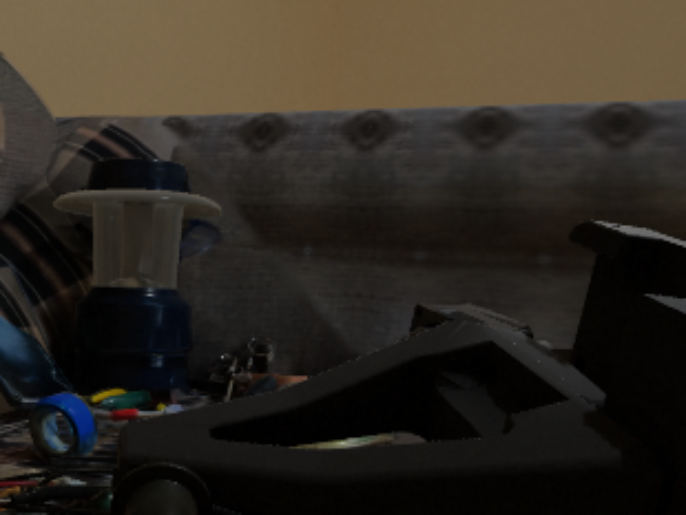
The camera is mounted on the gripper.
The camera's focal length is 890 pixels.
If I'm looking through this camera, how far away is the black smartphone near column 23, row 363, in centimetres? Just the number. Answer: 73.4
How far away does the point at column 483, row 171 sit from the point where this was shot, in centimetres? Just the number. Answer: 83.3
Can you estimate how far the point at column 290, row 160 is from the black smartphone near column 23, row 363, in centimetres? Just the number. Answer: 32.7
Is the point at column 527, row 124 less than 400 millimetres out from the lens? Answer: No
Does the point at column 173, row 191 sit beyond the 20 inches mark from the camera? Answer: Yes
